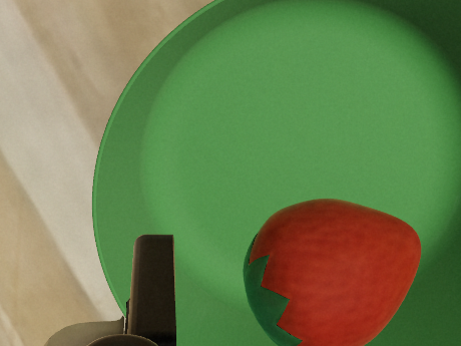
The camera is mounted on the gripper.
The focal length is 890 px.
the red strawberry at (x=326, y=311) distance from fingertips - 7 cm.
